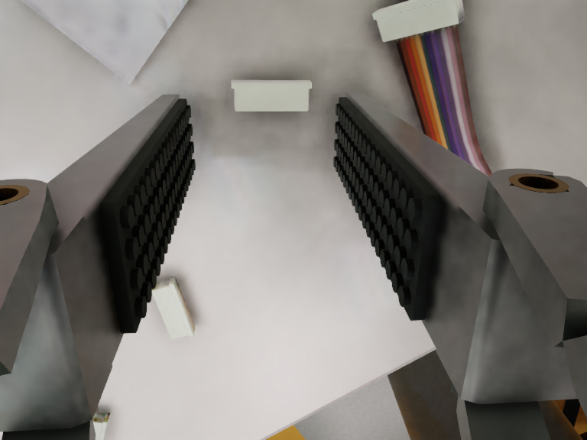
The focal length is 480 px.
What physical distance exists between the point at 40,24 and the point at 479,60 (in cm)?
12.0

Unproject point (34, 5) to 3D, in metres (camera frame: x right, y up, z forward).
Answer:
(-0.066, 0.054, 0.122)

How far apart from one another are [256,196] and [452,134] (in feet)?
0.201

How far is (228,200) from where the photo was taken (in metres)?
0.151

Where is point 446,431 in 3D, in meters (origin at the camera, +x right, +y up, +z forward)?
(0.148, -0.205, 0.468)

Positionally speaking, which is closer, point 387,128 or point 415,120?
point 387,128

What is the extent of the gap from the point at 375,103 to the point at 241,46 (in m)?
0.042

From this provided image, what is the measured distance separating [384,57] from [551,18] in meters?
0.048

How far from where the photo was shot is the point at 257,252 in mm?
160

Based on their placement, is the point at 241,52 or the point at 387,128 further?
the point at 241,52

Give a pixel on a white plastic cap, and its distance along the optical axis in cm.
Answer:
[272,96], 13.4 cm

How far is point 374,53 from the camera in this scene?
136 mm

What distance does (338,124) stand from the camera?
0.420ft

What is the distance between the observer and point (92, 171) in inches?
2.74

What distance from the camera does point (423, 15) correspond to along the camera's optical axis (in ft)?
0.396

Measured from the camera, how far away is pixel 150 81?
13.4 centimetres

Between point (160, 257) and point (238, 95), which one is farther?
point (238, 95)

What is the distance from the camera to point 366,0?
0.130 metres
